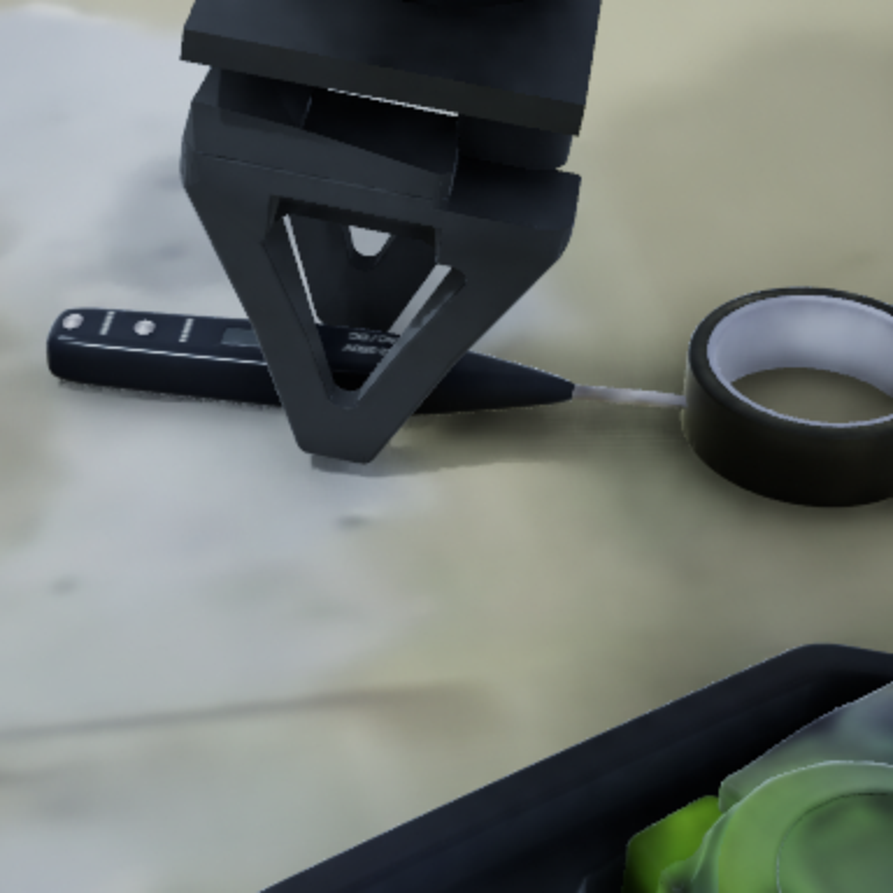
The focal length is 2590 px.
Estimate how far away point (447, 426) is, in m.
0.510
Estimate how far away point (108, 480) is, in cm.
49.6
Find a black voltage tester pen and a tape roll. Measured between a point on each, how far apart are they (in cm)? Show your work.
Black voltage tester pen: pixel (89, 359), depth ≈ 51.3 cm
Tape roll: pixel (822, 322), depth ≈ 51.9 cm
Offset in the image plane ≈ 14.7 cm
Depth offset = 51.9 − 51.3 = 0.6 cm
Total distance = √(offset in the image plane² + depth offset²) = √(14.7² + 0.6²) = 14.7 cm
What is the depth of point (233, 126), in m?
0.431
